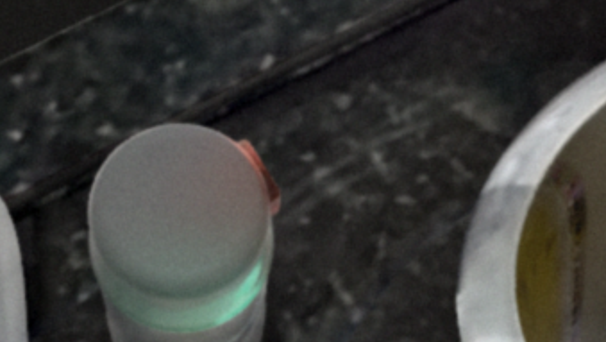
1. What distance separates the spot at <151, 33> from the camera (inches)? Leave out the unit.
42.6
2. From the spot at <531, 328>, how far is the spot at <578, 104> (inches)? Leave out the unit.
4.1
3. Please compare the spot at <240, 163> and the spot at <349, 38> and say which is nearer to the camera.
spot at <240, 163>
4. how far between the spot at <240, 163> and the spot at <151, 33>
Measure in inches. Leave out the unit.
7.7
5. How far apart are the spot at <503, 328> and the spot at <349, 38> in real space, point to point (inches)? Leave out the unit.
6.4
6. Given the spot at <531, 328> and the spot at <188, 131>, return the one closer to the camera.
spot at <188, 131>
7. How far back from the lens is the spot at <503, 328> (inches)? Leave out the unit.
38.7
